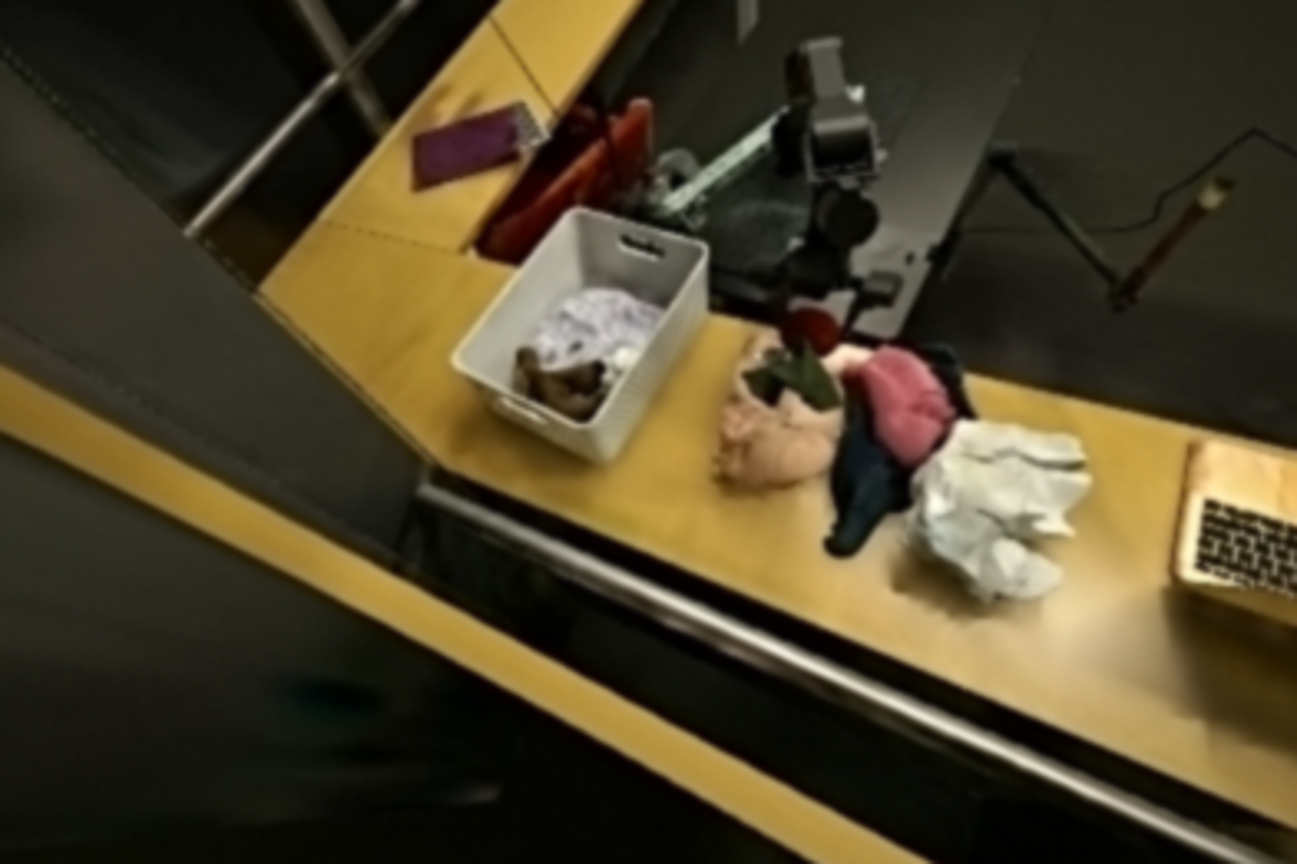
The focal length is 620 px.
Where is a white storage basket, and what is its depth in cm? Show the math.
Position in the image: (481, 355)
Edge pixels: (522, 423), (652, 228)
Apparent span = sqrt((652 - 522)^2 + (423 - 228)^2) = 234 px
Real span ≈ 40.4 cm
Depth = focal length * real span / apparent span = 620 * 40.4 / 234 = 107.0 cm
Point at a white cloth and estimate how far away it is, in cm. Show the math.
Position in the image: (977, 547)
Edge pixels: (967, 592), (1018, 425)
Apparent span = sqrt((1018 - 967)^2 + (592 - 425)^2) = 175 px
Real span ≈ 23.3 cm
Depth = focal length * real span / apparent span = 620 * 23.3 / 175 = 82.5 cm
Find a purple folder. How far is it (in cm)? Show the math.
Position in the image: (431, 147)
Edge pixels: (410, 164), (518, 132)
Apparent span = sqrt((518 - 410)^2 + (164 - 132)^2) = 113 px
Real span ≈ 29.3 cm
Depth = focal length * real span / apparent span = 620 * 29.3 / 113 = 160.8 cm
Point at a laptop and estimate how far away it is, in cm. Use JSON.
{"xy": [1278, 554], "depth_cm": 75.0}
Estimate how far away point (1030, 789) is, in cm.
56.9
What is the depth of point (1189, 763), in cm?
68.4
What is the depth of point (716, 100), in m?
1.431
